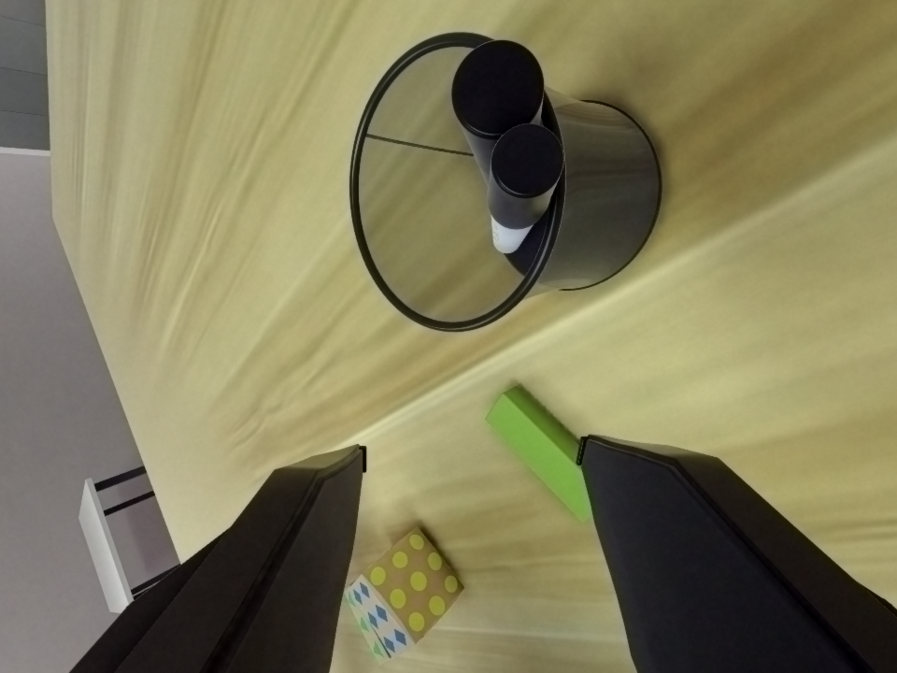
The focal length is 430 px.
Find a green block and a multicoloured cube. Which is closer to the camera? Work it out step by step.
Green block: at (563, 472), depth ≈ 21.8 cm
Multicoloured cube: at (411, 599), depth ≈ 29.0 cm
Comparison: 21.8 < 29.0
Closer to the camera: green block
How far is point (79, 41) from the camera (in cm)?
64.8
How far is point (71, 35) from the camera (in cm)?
67.0
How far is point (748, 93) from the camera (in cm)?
15.0
